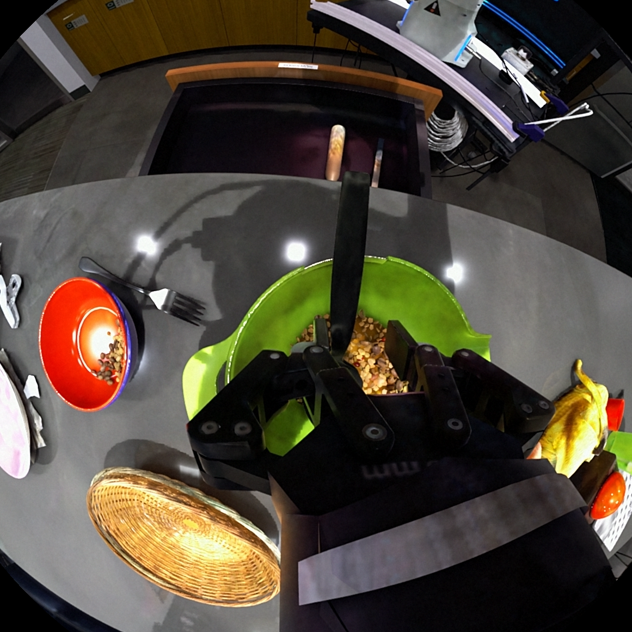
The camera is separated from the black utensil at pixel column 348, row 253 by 0.182 m.
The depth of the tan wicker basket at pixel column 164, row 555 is 0.218 m.
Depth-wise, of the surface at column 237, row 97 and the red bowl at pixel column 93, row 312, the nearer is the red bowl at pixel column 93, row 312.
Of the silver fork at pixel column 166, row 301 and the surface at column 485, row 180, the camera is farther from the surface at column 485, row 180.
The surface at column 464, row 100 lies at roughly 0.376 m from the camera.
